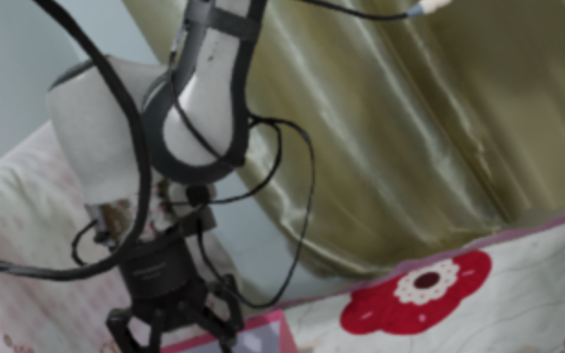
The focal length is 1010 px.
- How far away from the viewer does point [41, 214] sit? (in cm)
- Estimated at 126.3 cm.
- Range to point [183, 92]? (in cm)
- 94.5 cm.
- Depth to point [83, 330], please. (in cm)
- Its depth is about 122.2 cm.
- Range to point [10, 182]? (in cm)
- 125.5 cm, roughly.
